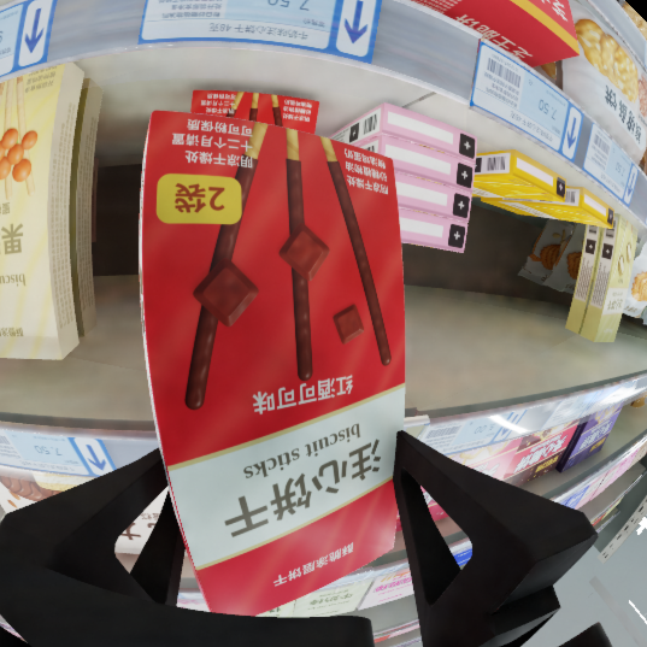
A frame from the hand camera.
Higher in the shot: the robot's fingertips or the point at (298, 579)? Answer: the robot's fingertips
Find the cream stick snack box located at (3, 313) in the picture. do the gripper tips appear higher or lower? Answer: lower
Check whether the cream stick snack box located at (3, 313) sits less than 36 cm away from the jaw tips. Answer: yes
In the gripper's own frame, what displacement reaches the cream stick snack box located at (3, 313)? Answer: 15.6 cm to the left / 4.7 cm up / 2.8 cm forward
